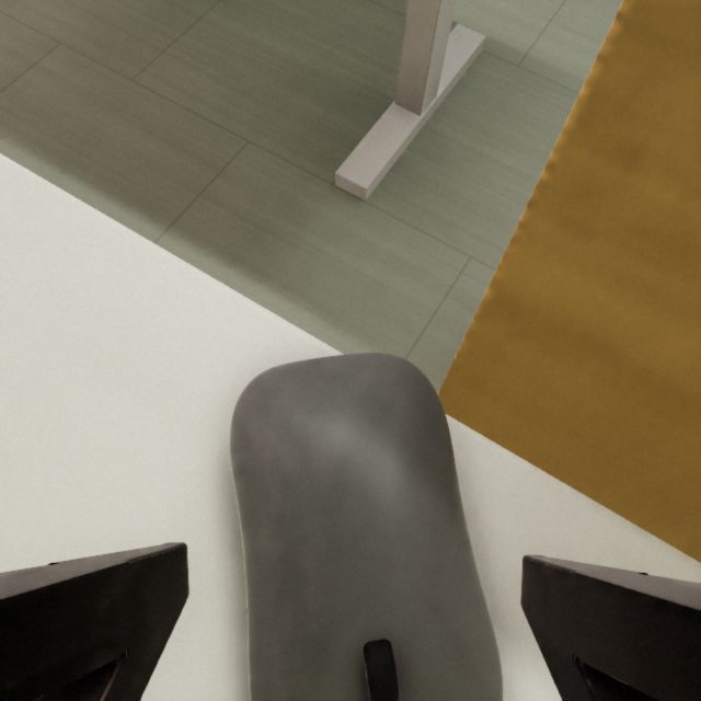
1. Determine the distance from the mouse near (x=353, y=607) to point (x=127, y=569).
~66 mm
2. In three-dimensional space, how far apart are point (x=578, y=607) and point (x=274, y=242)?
~1043 mm
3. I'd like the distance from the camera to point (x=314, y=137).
~1205 mm
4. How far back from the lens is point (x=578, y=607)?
~97 mm
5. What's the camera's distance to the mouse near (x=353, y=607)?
~141 mm
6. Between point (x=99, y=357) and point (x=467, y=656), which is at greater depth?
point (x=99, y=357)
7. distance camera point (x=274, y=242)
~1097 mm
